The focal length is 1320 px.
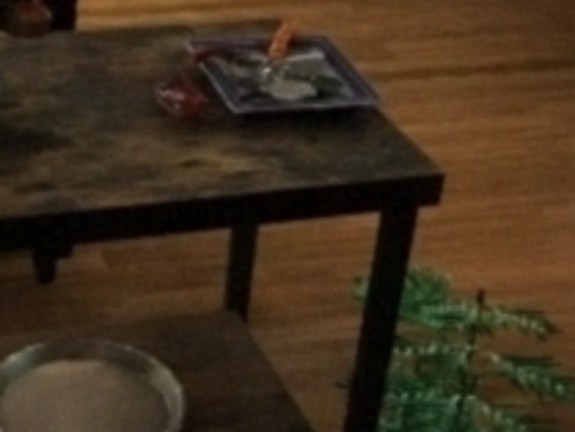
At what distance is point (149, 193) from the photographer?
1034 mm

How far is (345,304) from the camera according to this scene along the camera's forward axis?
2.35 meters

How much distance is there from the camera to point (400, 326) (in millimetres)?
2308

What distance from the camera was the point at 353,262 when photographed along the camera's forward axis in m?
2.47

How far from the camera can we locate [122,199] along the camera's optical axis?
1021mm

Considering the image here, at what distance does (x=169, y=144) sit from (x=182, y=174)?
0.178 ft

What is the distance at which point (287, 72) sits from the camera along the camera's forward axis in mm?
1254

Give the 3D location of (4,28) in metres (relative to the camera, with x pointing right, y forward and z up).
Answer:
(-0.234, 1.078, 0.156)

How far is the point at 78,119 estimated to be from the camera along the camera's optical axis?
1136mm

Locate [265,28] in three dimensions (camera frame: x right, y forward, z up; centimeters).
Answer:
(-2.2, 136.7, 19.2)

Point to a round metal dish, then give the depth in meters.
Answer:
[83,408], 1.331 meters

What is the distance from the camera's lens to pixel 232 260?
4.925 ft

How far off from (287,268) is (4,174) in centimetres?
141.6

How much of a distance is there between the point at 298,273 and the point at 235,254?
924mm
